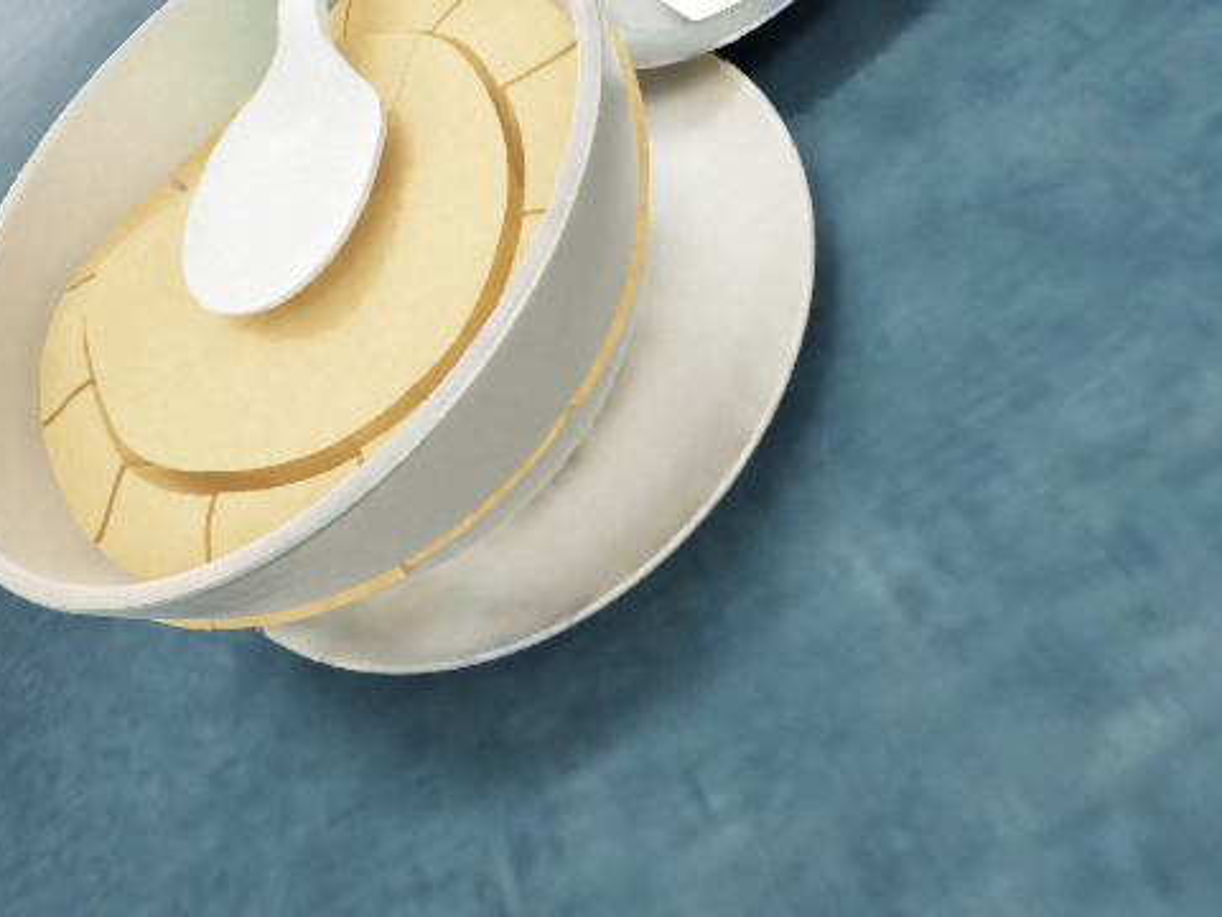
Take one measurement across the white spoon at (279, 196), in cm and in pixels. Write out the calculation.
True size ≈ 4.5 cm
Edges: (226, 315), (343, 57)
Size in pixels = √((343 − 226)² + (315 − 57)²) = 283 px
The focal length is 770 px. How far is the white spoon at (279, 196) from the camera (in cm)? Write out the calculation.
Distance from the camera = focal length × true size ÷ size in pixels = 770 × 4.5 ÷ 283 = 12.2 cm
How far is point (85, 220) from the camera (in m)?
0.143
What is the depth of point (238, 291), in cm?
11.4
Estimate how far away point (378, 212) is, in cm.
11.7
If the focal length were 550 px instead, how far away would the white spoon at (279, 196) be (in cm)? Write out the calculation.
Distance from the camera = focal length × true size ÷ size in pixels = 550 × 4.5 ÷ 283 = 8.7 cm
